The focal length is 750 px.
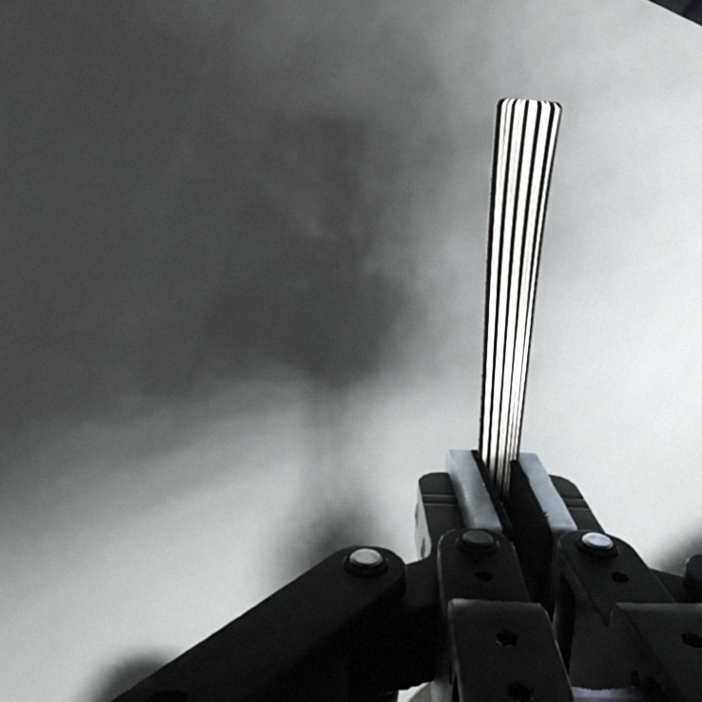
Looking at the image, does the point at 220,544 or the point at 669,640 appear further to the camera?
the point at 220,544

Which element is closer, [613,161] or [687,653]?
[687,653]

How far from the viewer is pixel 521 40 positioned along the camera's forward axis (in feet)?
0.703

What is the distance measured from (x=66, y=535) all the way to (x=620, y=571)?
7.71 inches

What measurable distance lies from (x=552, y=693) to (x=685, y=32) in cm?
20.0

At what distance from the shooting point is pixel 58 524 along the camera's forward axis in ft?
0.832

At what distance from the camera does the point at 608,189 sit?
22.6cm

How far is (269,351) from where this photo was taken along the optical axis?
0.782ft

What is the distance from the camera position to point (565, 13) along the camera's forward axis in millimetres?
212

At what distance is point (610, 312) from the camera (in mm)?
236

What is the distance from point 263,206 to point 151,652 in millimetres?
159

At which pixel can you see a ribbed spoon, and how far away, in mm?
[504,411], 155 mm

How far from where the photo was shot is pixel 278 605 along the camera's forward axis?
0.344 feet

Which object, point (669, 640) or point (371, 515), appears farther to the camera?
point (371, 515)

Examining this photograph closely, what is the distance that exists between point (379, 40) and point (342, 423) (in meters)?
0.117

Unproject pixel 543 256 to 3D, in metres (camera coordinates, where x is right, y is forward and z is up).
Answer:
(0.060, 0.231, 0.029)

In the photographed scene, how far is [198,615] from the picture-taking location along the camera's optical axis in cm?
26.3

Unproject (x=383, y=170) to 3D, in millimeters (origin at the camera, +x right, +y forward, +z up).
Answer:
(10, 224, 54)
